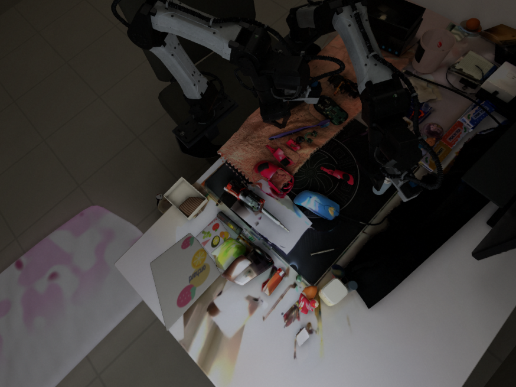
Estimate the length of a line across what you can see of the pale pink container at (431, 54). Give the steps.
Actual span ≈ 8.8 cm
Edge pixels: (419, 40), (443, 59)
Apparent span = √((443 − 419)² + (59 − 40)²) = 31 px
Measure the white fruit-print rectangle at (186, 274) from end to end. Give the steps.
Actual span ≈ 16.5 cm
Edge pixels: (158, 297), (210, 256)
Apparent span = √((210 − 158)² + (297 − 256)²) = 66 px
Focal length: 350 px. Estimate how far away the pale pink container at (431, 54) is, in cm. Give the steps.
Distance from the camera = focal length × actual span ÷ apparent span = 350 × 8.8 ÷ 31 = 99.4 cm
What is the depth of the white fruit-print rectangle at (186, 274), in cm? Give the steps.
Distance from the camera = focal length × actual span ÷ apparent span = 350 × 16.5 ÷ 66 = 87.5 cm
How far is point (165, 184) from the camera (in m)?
1.81
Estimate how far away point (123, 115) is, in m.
2.03
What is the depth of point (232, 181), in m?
0.96
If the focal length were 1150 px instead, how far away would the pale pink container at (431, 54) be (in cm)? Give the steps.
Distance from the camera = focal length × actual span ÷ apparent span = 1150 × 8.8 ÷ 31 = 326.5 cm
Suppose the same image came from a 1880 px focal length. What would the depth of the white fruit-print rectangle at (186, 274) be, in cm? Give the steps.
Distance from the camera = focal length × actual span ÷ apparent span = 1880 × 16.5 ÷ 66 = 470.0 cm
